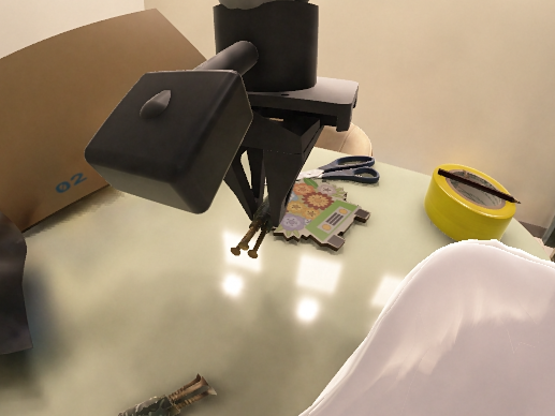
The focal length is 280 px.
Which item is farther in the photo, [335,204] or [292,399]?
[335,204]

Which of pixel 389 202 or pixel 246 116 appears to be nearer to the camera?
pixel 246 116

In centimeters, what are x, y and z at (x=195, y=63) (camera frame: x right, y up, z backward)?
(-14.1, 25.6, -42.8)

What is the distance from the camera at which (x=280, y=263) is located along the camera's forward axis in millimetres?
240

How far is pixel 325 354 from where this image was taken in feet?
0.56

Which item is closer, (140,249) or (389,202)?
(140,249)

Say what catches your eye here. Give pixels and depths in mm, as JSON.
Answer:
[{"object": "blue handled scissors", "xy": [339, 169], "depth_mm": 366}, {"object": "green jeep cutout", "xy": [322, 214], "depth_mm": 285}, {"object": "dark brown pencil", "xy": [501, 195], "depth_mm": 253}]

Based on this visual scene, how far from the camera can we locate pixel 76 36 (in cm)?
36.2

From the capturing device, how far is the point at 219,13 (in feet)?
0.36

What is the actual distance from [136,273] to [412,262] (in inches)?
9.99

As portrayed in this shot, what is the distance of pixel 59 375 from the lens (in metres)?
0.13

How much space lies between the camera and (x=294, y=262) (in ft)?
0.79

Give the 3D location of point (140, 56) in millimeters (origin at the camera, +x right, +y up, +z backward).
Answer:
(-239, 268, -393)

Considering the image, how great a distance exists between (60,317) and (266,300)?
17.5 cm

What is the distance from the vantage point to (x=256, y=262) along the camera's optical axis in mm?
240

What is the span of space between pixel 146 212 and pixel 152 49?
0.33 m

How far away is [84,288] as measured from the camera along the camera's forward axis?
195 millimetres
